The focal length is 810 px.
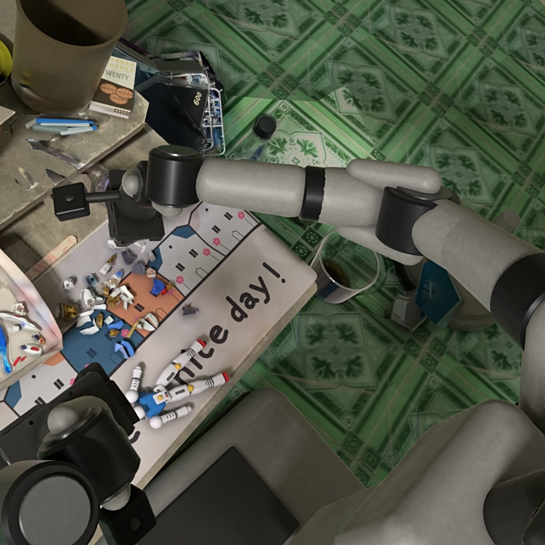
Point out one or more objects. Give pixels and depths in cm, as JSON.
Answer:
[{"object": "dark blue angular block", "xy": [433, 284], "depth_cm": 159.3}]

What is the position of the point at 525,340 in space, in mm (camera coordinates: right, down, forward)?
(226, 61, 726)

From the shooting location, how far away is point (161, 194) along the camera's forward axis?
0.92 m

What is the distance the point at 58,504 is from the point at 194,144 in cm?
104.8

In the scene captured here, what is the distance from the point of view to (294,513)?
117.6cm

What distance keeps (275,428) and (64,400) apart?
584mm

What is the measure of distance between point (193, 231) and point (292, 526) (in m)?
0.46

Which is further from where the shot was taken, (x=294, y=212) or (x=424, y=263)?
(x=424, y=263)

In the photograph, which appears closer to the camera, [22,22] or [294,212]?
[294,212]

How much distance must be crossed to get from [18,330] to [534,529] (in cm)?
75.6

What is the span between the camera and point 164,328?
1.17m

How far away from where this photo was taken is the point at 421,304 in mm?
1560

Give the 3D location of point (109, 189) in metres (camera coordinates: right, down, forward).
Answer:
(-0.218, -0.112, 1.091)

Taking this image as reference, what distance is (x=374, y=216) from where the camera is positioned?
0.94m

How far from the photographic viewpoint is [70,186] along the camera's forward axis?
41.31 inches

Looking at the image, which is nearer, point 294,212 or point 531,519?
point 531,519

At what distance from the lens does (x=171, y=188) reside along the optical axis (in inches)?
36.12

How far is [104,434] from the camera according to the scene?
56.3 cm
